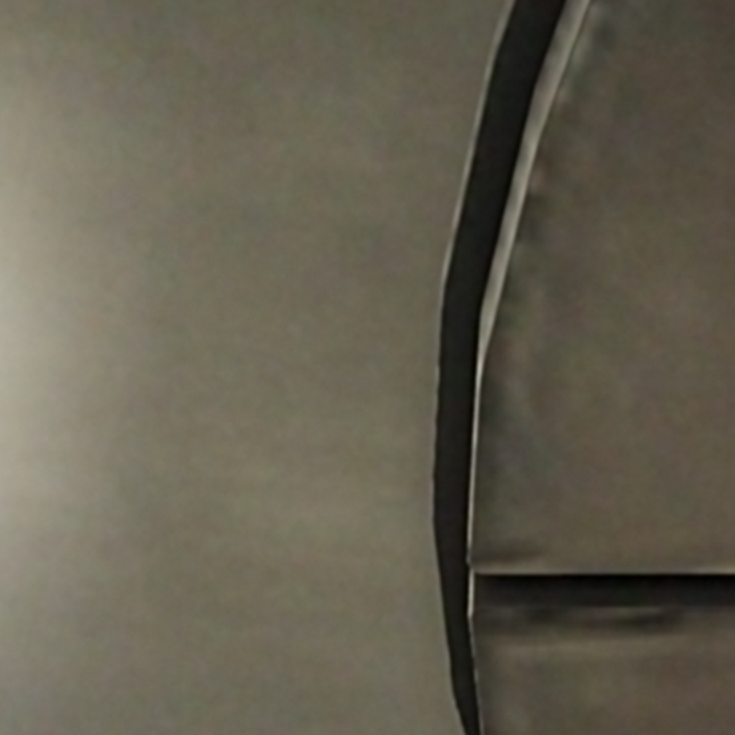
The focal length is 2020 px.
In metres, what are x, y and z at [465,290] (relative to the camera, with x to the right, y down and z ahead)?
(0.006, -0.005, 0.127)

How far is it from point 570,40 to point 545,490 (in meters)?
0.03

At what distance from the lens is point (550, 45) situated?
0.12 meters

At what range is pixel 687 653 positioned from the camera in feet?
0.42

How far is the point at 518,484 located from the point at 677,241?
0.02 metres

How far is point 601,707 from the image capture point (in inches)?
5.17

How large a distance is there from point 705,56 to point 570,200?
0.036ft

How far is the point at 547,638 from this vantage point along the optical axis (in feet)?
0.42

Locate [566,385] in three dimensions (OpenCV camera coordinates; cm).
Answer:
(1.2, 0.1, 12.0)

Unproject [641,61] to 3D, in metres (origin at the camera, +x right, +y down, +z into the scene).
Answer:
(0.015, -0.017, 0.110)

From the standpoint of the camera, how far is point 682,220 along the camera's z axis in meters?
0.11

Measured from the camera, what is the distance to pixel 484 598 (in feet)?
0.42

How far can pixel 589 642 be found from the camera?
129 millimetres

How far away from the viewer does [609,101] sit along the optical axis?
111mm

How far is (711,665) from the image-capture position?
0.13 meters

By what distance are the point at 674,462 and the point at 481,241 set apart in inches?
0.72
